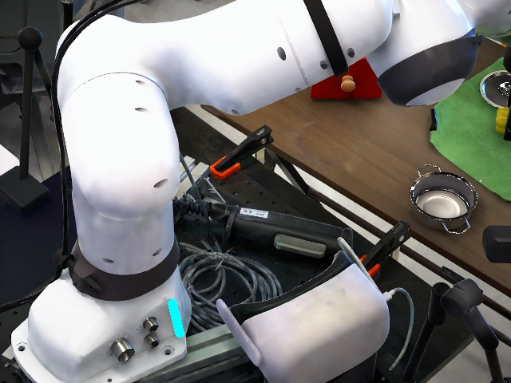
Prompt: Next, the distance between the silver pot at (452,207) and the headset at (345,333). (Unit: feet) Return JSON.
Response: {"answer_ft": 1.6}

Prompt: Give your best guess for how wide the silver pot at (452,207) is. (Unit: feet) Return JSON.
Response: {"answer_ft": 0.3}

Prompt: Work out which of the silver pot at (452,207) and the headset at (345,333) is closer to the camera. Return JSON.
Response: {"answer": "headset"}

